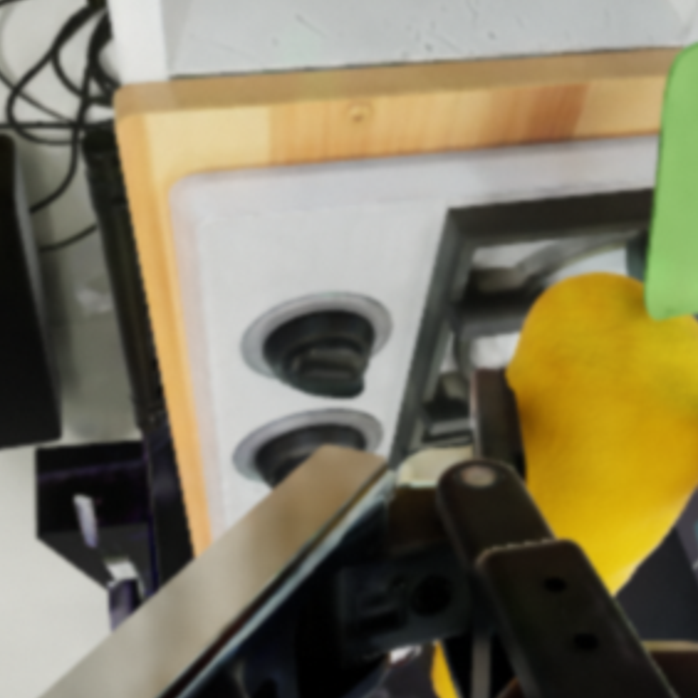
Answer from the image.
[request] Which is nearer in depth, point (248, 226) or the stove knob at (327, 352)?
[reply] Point (248, 226)
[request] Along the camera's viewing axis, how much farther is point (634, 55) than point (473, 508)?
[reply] Around 13.9 cm
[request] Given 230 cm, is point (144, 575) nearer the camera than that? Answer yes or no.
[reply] Yes
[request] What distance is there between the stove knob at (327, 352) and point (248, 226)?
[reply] Around 5.6 cm
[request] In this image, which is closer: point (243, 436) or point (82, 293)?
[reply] Point (243, 436)
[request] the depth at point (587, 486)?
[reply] Around 15.0 cm
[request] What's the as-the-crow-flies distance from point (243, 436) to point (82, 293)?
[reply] Around 90.8 cm
